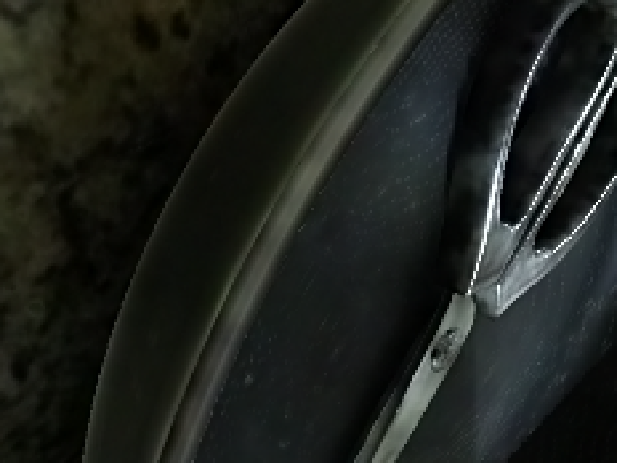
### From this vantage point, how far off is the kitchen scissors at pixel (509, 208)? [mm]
194 millimetres

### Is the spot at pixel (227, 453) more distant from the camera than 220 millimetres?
Nope

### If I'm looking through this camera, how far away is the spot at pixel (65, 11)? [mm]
85 millimetres

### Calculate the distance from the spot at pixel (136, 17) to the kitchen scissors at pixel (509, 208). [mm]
129 millimetres

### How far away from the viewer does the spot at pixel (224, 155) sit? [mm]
90 millimetres

